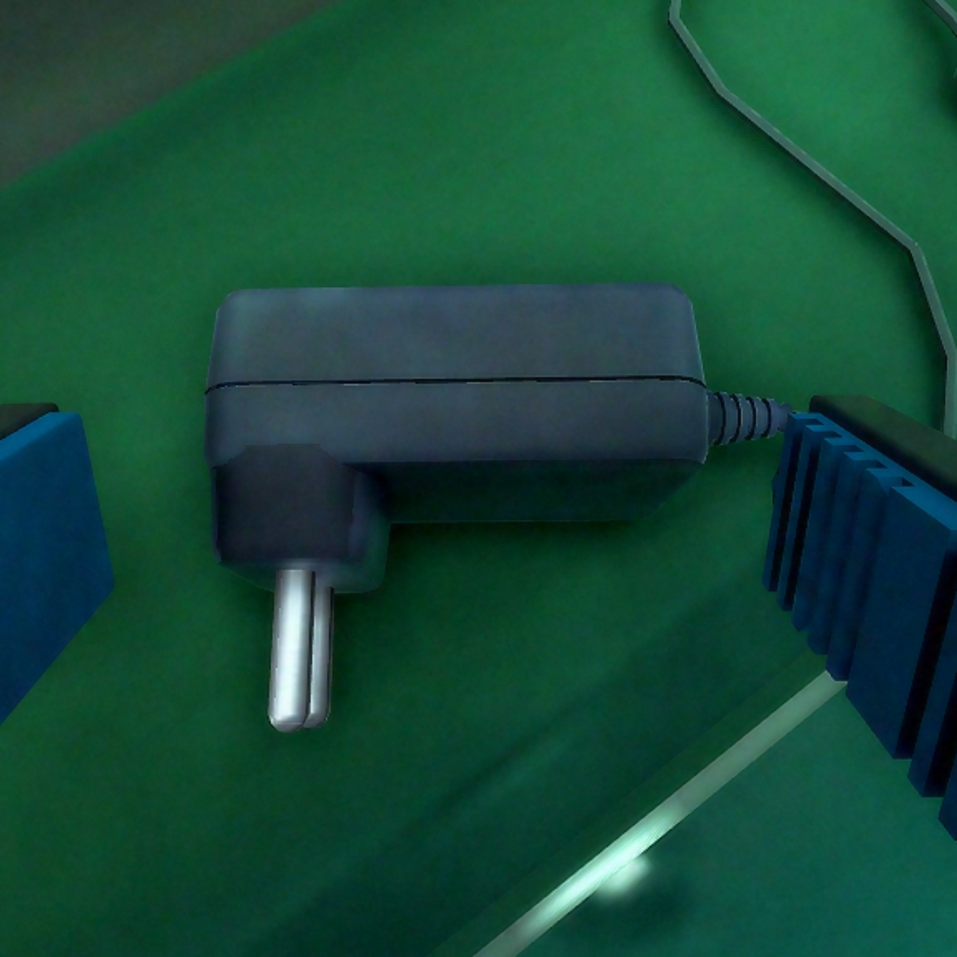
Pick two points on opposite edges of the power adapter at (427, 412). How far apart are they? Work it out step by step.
Physical span ≈ 6.1 cm
Edge pixels: (211, 550), (634, 282)
Span in the image = √((634 - 211)² + (550 - 282)²) = 501 px
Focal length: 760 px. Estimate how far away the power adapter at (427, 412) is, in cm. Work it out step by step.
Depth = focal length × physical span / span in the image = 760 × 6.1 / 501 = 9.3 cm
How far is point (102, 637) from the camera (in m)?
0.12
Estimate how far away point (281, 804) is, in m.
0.11
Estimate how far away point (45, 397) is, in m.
0.13
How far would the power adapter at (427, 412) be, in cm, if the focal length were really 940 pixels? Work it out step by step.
Depth = focal length × physical span / span in the image = 940 × 6.1 / 501 = 11.4 cm
